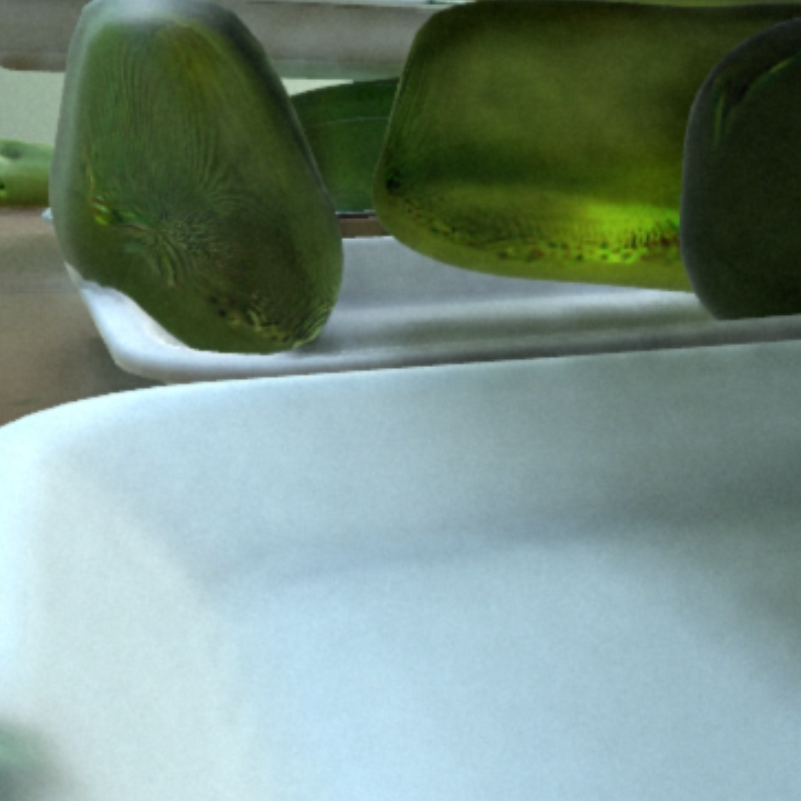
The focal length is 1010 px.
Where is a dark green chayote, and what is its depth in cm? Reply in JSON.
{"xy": [204, 248], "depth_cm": 15.8}
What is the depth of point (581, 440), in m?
0.11
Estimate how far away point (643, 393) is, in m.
0.12
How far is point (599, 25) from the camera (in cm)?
20.7
